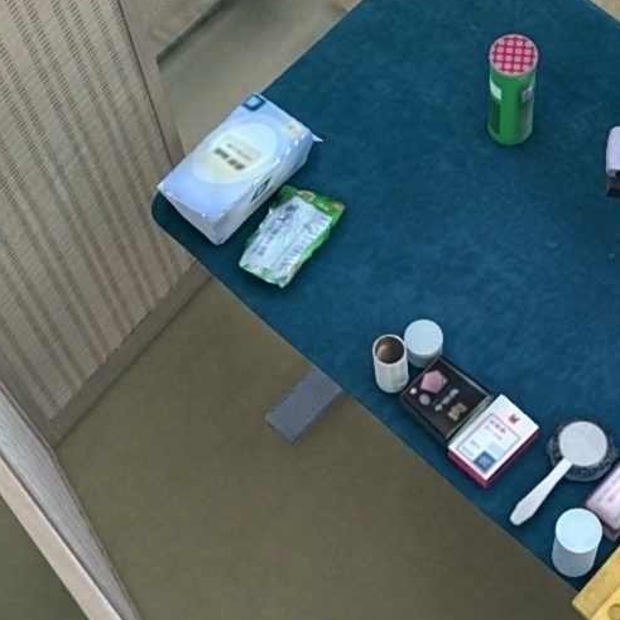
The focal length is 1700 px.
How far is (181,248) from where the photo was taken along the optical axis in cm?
307.9

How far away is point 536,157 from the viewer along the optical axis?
2470mm

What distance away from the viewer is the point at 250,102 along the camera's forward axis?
241.2 centimetres

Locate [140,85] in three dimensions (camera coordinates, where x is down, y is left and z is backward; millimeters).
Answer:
(-344, 259, -2598)

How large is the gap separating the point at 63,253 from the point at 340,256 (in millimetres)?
517

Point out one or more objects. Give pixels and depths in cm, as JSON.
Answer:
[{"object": "pale blue tissue box", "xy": [227, 166], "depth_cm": 237.2}, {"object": "white handled utensil", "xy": [589, 455], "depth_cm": 224.9}]

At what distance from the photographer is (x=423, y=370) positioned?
7.715 ft

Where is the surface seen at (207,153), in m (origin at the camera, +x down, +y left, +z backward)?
(-0.220, 0.144, -2.387)

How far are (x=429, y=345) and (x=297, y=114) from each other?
0.45m

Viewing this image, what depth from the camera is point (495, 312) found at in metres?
2.38

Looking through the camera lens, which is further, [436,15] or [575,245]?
[436,15]

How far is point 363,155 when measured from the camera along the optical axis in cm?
249.4

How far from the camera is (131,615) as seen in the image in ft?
9.33

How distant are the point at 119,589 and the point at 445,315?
0.87m

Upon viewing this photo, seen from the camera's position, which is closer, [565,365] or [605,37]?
[565,365]

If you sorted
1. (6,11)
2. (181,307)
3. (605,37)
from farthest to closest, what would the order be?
1. (181,307)
2. (605,37)
3. (6,11)

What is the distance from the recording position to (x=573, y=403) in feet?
7.59

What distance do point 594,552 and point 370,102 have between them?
77.5 centimetres
